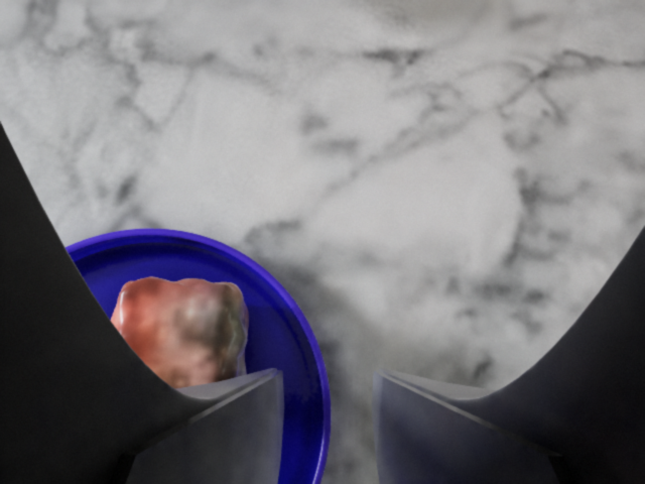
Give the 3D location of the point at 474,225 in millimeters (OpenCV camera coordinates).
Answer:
(39, -4, 151)

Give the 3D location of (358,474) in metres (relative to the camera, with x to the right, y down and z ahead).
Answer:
(0.008, 0.053, 0.134)

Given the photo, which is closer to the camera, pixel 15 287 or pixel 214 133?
pixel 15 287

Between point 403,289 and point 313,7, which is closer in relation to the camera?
point 403,289

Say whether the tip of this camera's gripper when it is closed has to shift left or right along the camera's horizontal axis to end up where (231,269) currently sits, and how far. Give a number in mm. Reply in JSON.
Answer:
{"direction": "left", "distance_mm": 24}

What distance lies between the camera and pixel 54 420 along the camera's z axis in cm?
2.8

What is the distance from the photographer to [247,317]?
0.134m

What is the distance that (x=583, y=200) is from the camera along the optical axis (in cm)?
15.4

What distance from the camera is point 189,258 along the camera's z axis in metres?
0.146

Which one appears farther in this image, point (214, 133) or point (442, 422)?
point (214, 133)

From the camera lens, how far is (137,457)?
0.119 ft

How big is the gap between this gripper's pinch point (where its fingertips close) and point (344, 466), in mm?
22

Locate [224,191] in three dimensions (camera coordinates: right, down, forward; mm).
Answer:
(-26, -13, 153)

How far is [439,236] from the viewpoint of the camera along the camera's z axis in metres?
0.150

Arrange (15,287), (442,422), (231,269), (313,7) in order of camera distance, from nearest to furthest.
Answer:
(15,287) → (442,422) → (231,269) → (313,7)

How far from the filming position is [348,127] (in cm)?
15.9

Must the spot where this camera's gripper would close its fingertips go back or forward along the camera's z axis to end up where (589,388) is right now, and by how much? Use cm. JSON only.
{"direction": "back", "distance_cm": 9.3}

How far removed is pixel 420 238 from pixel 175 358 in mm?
68

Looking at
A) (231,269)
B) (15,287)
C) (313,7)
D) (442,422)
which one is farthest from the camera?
(313,7)

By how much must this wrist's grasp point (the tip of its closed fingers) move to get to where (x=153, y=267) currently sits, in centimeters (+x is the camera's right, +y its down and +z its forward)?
(-4.3, -2.5, 1.9)

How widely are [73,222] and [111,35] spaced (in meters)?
0.056

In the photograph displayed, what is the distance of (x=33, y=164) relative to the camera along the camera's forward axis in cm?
15.5

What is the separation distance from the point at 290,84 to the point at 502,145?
0.198 ft

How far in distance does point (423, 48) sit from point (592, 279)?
0.078m

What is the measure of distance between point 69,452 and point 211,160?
0.432 ft

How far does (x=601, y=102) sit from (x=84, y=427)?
167 millimetres

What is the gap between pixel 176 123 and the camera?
0.522 ft
